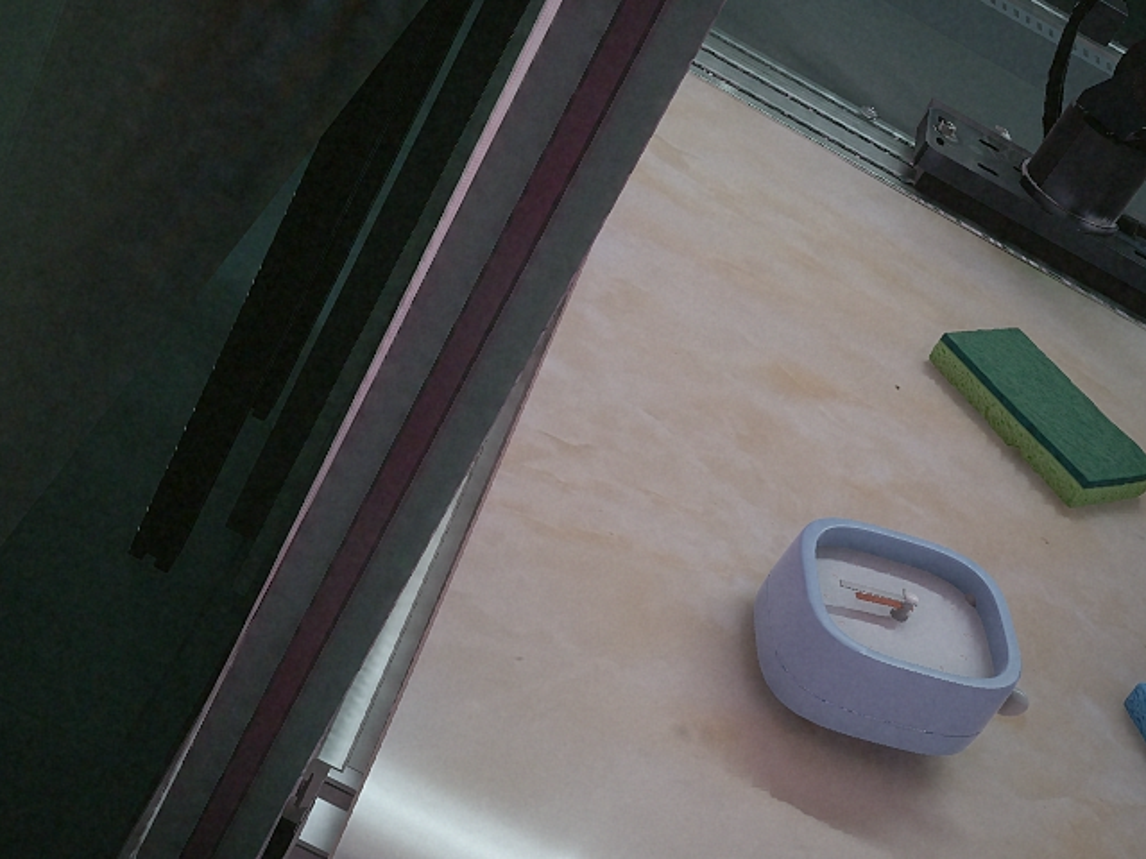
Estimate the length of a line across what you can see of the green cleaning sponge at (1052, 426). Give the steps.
Actual span ≈ 12.2 cm
Edge pixels: (957, 331), (1126, 499)
Span in the image = √((1126 - 957)² + (499 - 331)²) = 238 px
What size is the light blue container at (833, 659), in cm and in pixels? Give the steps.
Actual span ≈ 10.6 cm
Edge pixels: (754, 599), (1020, 675)
Span in the image = √((1020 - 754)² + (675 - 599)²) = 277 px
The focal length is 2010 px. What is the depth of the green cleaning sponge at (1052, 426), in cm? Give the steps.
Distance from the camera = focal length · actual span / span in the image = 2010 · 12.2 / 238 = 103.0 cm
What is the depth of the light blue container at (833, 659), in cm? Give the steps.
Distance from the camera = focal length · actual span / span in the image = 2010 · 10.6 / 277 = 76.9 cm
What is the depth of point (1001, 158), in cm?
125.8
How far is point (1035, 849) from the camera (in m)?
0.770
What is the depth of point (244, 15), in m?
0.653
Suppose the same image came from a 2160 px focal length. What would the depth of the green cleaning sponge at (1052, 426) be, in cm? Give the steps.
Distance from the camera = focal length · actual span / span in the image = 2160 · 12.2 / 238 = 110.7 cm
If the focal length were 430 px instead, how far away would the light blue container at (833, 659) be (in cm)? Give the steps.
Distance from the camera = focal length · actual span / span in the image = 430 · 10.6 / 277 = 16.5 cm
